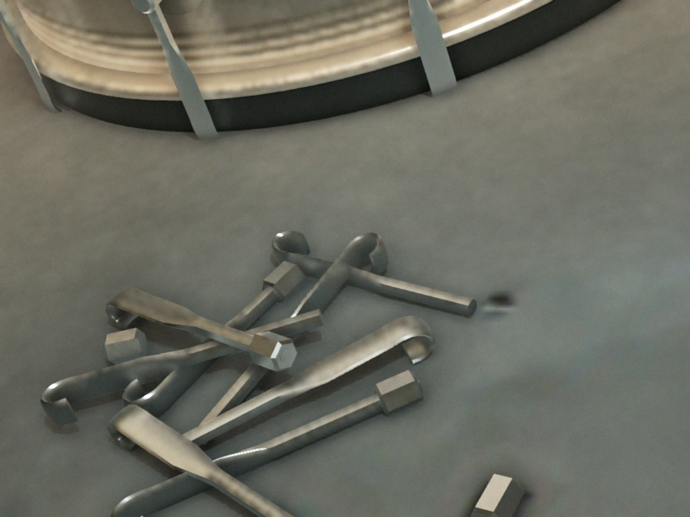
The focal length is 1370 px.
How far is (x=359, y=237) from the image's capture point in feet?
1.54

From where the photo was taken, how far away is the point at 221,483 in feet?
1.32

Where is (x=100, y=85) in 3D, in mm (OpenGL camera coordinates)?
(-107, 75, -595)

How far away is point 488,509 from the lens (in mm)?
368

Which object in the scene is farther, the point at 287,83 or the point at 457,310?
the point at 287,83

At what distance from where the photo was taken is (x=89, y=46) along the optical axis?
1.972ft

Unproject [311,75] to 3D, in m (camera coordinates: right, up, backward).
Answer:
(-0.013, 0.073, -0.548)

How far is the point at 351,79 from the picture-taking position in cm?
54.9

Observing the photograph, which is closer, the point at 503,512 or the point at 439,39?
the point at 503,512

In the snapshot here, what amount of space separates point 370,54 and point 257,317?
0.13 metres

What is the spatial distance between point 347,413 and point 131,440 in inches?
2.95

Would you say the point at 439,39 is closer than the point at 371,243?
No

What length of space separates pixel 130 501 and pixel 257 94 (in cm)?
20.5

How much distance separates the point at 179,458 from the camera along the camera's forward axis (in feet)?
1.37

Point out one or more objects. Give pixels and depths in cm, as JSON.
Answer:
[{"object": "loose hook bolt", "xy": [159, 439], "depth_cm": 42.5}]

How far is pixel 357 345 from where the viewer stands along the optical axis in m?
0.43

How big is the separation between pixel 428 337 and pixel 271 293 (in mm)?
69

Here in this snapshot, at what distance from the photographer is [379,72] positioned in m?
0.55
